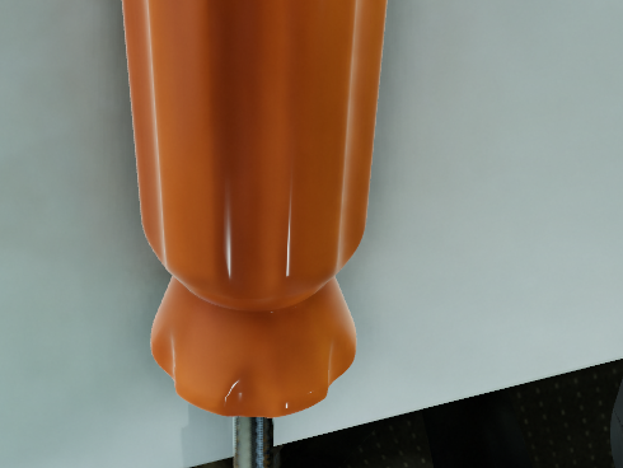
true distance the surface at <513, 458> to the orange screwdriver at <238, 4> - 83.3 cm
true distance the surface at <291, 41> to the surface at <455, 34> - 4.0 cm
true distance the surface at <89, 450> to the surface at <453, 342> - 7.0 cm
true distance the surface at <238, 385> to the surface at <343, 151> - 3.7 cm
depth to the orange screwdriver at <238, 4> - 9.5 cm
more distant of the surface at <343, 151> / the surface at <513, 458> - the surface at <513, 458>
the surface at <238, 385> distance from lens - 12.6 cm
